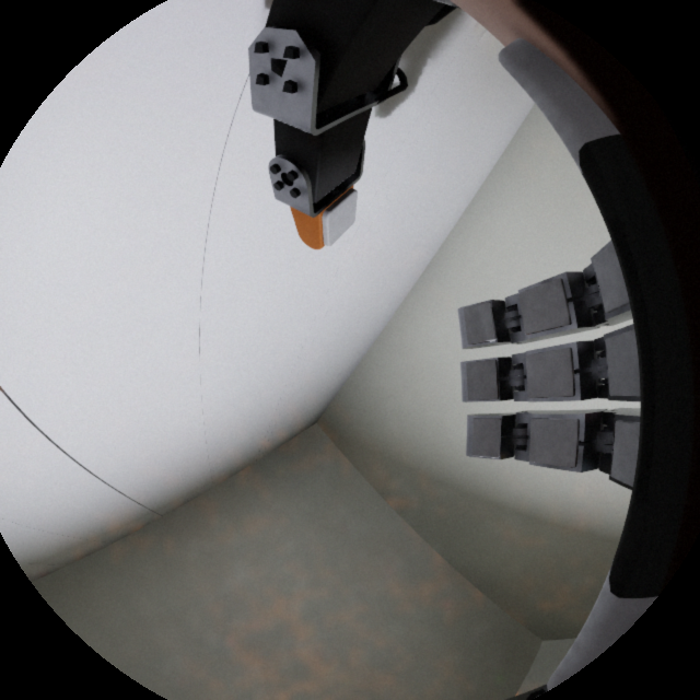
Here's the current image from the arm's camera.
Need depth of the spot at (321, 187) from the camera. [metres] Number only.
0.088
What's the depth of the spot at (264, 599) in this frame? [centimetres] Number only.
88.9
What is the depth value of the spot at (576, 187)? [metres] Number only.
0.484
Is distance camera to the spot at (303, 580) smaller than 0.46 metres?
no
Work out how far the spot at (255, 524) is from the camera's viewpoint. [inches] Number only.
45.4
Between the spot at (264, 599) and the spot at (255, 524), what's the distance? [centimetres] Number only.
42.4
